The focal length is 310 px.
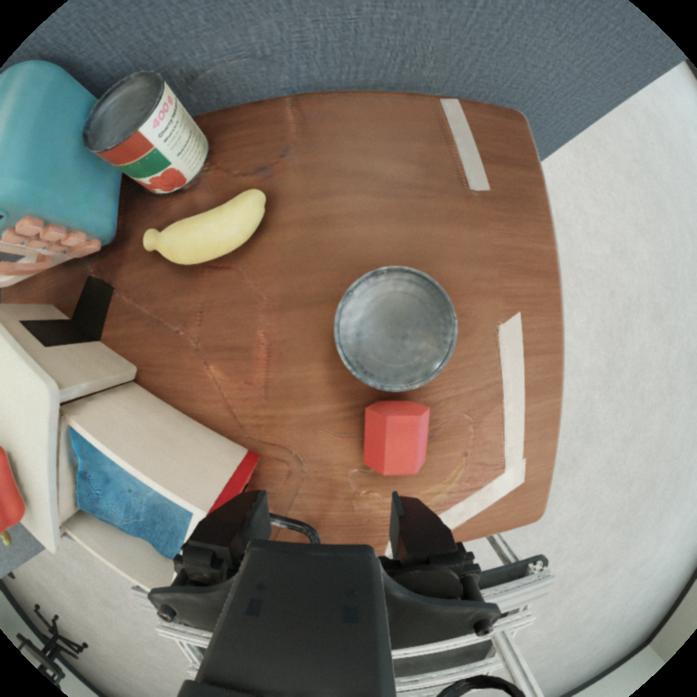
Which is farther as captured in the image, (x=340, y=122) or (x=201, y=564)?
(x=340, y=122)

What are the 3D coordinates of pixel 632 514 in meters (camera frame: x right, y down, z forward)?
(1.570, 0.917, 1.006)

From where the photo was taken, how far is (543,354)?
0.214 m

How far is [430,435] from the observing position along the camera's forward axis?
0.711 ft

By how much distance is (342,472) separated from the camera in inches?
8.55

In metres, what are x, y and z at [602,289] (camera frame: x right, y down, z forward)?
(0.975, -0.225, 0.889)

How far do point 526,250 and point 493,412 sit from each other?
131mm

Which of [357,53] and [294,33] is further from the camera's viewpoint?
[357,53]

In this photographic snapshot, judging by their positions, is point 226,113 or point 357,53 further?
point 226,113

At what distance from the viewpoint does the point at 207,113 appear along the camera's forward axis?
0.189 m

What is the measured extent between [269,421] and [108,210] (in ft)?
0.668

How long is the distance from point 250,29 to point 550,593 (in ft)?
6.967

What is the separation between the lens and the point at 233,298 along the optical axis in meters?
0.204

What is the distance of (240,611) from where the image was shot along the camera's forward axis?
36 millimetres

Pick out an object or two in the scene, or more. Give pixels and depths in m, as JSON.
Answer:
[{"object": "yellow toy banana", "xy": [220, 232], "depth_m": 0.173}, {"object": "red hexagonal block", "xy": [399, 451], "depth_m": 0.179}]

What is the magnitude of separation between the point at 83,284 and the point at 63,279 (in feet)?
0.111

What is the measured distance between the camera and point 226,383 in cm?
20.9

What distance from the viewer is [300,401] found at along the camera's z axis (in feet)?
0.694
